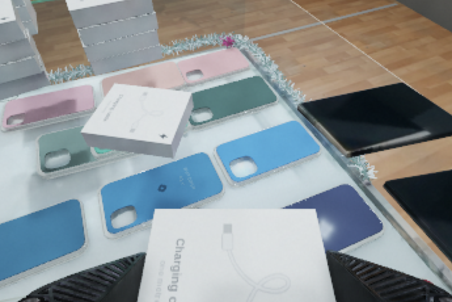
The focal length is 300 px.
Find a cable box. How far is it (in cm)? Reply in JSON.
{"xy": [101, 68], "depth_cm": 33.4}
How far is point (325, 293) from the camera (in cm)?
12.1
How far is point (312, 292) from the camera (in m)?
0.121
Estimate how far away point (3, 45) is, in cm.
27.7
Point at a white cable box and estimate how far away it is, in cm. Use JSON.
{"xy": [261, 279], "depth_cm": 12.4}
